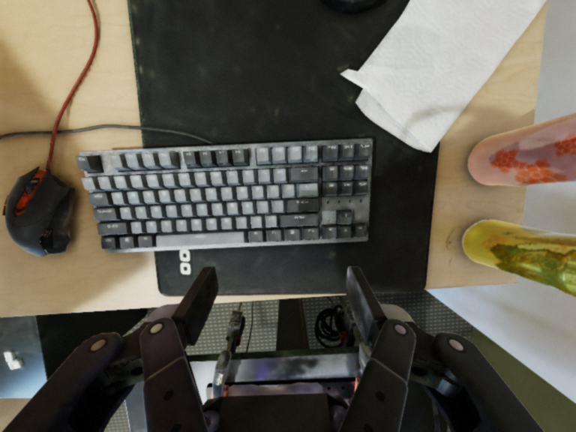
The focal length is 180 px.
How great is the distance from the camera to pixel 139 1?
22.2 cm

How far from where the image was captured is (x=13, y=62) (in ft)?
0.764

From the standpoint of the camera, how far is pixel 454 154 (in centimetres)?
25.5

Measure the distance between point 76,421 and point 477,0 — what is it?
49.0cm

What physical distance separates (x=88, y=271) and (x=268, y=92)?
1.201 feet

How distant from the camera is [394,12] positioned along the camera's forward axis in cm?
22.8

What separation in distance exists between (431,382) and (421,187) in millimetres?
250

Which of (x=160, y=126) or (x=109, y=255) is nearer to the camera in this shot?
(x=160, y=126)

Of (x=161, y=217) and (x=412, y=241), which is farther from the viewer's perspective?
(x=412, y=241)

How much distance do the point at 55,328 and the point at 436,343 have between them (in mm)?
1143

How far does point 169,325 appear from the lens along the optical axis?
0.076 meters

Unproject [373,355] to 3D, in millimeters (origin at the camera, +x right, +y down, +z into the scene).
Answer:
(31, 51, 66)

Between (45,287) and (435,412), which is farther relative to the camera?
(435,412)

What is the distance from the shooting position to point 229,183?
8.63 inches

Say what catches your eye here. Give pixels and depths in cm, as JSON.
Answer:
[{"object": "white paper", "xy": [424, 40], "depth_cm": 22.9}, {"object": "mouse cable", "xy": [55, 125], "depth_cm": 23.5}, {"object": "black cable", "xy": [86, 128], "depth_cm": 24.0}, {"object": "yellow can", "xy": [515, 257], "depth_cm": 19.6}, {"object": "pink can", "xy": [547, 139], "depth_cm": 17.2}, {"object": "black computer mouse", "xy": [29, 218], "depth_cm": 22.4}]

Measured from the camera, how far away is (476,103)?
246 mm

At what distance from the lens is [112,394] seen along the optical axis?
0.071 meters

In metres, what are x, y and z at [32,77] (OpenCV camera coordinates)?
(-0.331, -0.179, 0.235)
